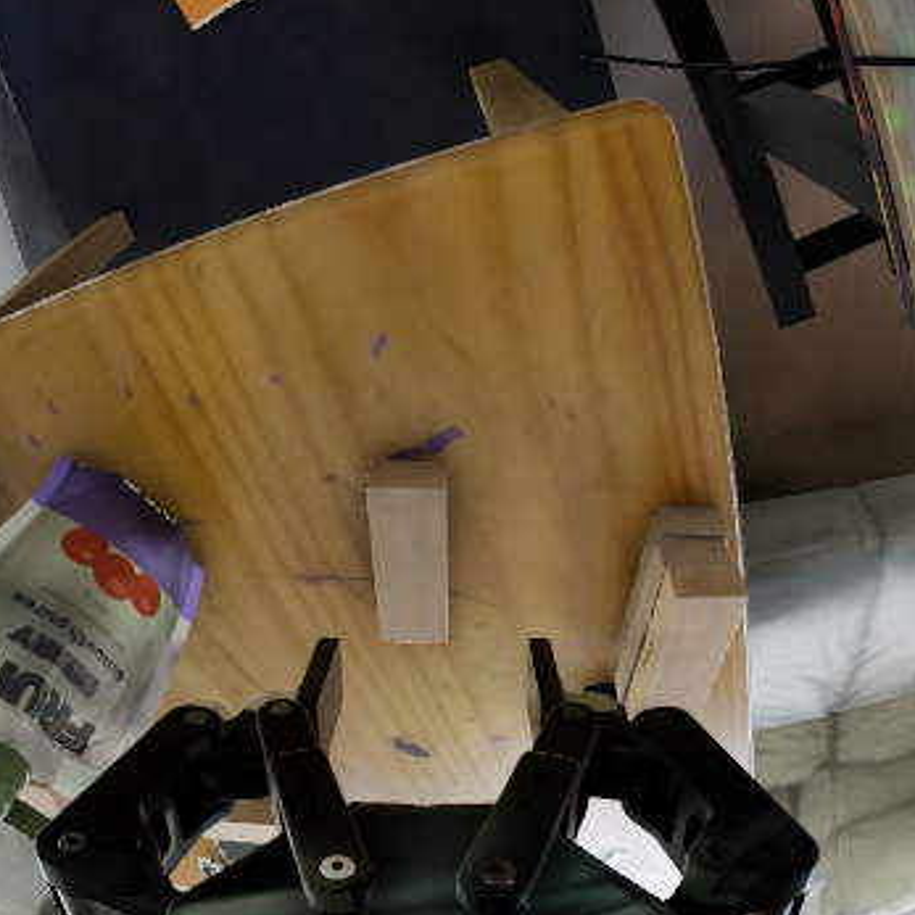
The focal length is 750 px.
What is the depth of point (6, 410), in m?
0.240
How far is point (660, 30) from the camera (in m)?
1.058
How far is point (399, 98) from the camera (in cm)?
69.7
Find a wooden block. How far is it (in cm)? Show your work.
Location: (420, 599)
Edges: (372, 552), (447, 552)
Apparent size = 447 − 372 = 75 px
Physical size ≈ 2.5 cm
Distance from the camera = focal length × physical size / apparent size = 750 × 2.5 / 75 = 25.0 cm
